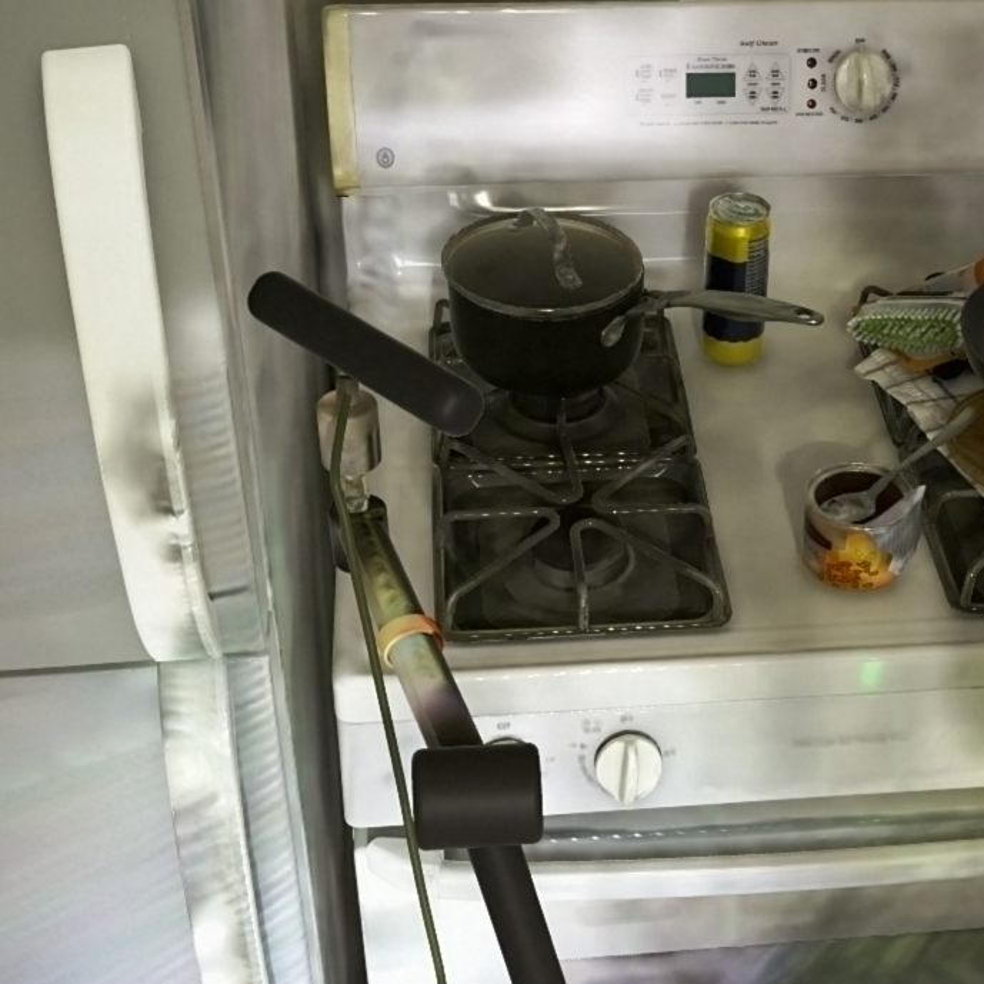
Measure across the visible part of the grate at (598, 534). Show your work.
Real span ≈ 22.0 cm
Edges: (432, 540), (713, 531)
Span in the image = √((713 - 432)² + (540 - 531)²) = 281 px
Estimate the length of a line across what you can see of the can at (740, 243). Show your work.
Real span ≈ 5.6 cm
Edges: (705, 241), (770, 245)
Span in the image = √((770 - 705)² + (245 - 241)²) = 65 px
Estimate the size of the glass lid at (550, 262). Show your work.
Real span ≈ 16.7 cm
Edges: (441, 262), (642, 262)
Span in the image = 642 - 441 = 201 px
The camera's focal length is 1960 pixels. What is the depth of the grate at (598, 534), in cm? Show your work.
Distance = focal length · real span / span in the image = 1960 · 22.0 / 281 = 153.5 cm
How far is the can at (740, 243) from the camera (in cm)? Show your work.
Distance = focal length · real span / span in the image = 1960 · 5.6 / 65 = 168.9 cm
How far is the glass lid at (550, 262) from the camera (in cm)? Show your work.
Distance = focal length · real span / span in the image = 1960 · 16.7 / 201 = 162.8 cm
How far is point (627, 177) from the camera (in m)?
1.752
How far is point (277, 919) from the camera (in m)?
1.399
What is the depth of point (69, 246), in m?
1.010
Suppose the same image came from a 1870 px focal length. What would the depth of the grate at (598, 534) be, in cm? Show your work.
Distance = focal length · real span / span in the image = 1870 · 22.0 / 281 = 146.4 cm
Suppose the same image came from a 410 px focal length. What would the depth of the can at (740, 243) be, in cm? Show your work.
Distance = focal length · real span / span in the image = 410 · 5.6 / 65 = 35.3 cm
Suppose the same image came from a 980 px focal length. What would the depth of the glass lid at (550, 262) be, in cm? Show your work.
Distance = focal length · real span / span in the image = 980 · 16.7 / 201 = 81.4 cm
